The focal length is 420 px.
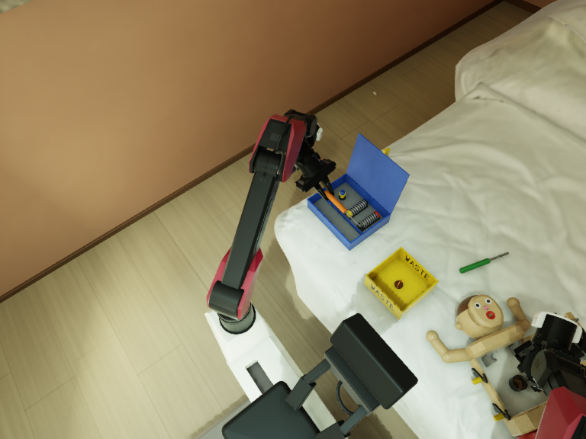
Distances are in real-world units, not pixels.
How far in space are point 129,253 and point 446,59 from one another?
2.043 m

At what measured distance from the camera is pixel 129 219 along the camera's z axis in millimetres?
1935

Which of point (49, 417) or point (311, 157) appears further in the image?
point (49, 417)

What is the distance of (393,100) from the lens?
228.3cm

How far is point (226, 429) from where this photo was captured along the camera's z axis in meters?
0.491

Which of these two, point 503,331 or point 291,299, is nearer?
point 503,331

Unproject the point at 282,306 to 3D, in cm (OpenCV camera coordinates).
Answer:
(-4.2, 35.6, 169.5)

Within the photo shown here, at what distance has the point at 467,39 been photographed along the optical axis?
2.518 meters

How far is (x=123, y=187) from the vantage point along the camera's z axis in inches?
70.60

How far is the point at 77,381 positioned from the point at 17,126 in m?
0.956

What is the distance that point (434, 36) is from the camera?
2.491 meters

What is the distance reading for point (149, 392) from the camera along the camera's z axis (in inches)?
61.08

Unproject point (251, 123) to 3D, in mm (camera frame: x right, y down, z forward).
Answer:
(-201, -468, 2014)

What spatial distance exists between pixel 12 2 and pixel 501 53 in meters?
1.520

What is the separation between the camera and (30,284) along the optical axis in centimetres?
181.9

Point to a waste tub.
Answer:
(387, 277)

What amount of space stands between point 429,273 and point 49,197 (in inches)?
55.39

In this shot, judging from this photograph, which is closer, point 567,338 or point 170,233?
point 567,338
